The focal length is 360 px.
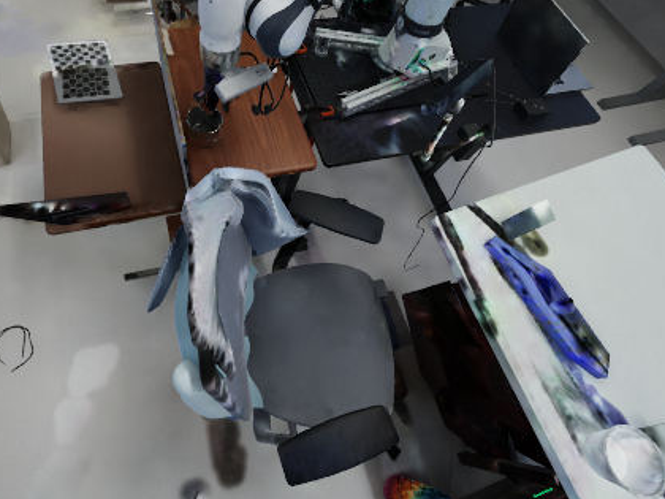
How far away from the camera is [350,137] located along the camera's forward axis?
1.12 m

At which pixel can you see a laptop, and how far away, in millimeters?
(535,24), 1353 millimeters

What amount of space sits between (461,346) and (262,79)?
1153mm

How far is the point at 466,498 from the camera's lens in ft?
5.22

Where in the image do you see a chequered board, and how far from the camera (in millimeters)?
(75, 65), 982 millimeters

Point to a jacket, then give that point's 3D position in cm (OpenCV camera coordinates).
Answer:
[197,304], at (-22.2, 8.9, 53.4)

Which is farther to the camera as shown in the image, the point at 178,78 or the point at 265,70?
the point at 178,78

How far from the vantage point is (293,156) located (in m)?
1.01

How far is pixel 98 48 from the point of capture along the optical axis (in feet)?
3.40

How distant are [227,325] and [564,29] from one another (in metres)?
1.32

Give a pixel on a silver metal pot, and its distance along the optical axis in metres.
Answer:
[197, 122], 0.942 metres

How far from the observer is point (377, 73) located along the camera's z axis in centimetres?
124.3

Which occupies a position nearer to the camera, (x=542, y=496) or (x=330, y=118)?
(x=330, y=118)

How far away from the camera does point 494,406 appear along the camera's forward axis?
1554mm

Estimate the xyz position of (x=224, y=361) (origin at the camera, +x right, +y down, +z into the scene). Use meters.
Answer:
(-0.184, 0.180, 0.555)

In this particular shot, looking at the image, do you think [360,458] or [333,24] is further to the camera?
[333,24]

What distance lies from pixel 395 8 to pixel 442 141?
451 millimetres

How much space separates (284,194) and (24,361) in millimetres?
1313

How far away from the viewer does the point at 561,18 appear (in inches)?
50.00

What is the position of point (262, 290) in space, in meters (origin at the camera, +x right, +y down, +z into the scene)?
(-0.249, 0.132, 1.126)

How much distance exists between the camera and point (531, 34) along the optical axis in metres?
1.38
